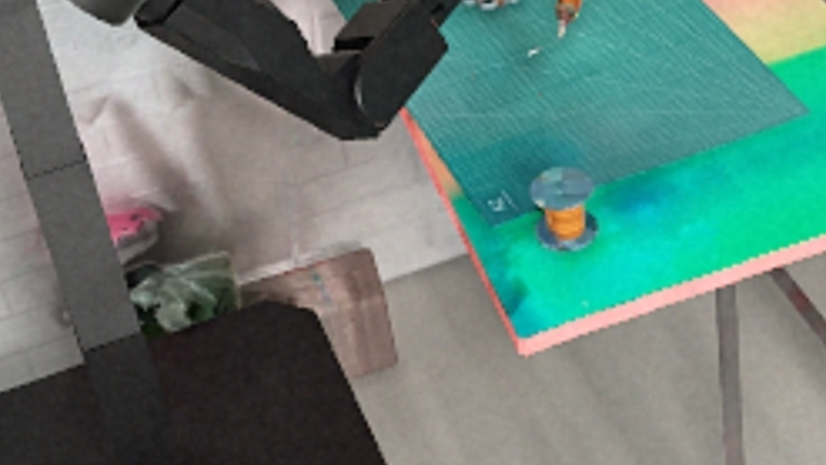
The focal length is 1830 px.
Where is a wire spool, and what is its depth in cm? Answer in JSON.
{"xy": [570, 192], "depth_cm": 212.3}
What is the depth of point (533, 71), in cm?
242.5
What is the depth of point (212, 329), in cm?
285.1
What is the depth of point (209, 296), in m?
2.93
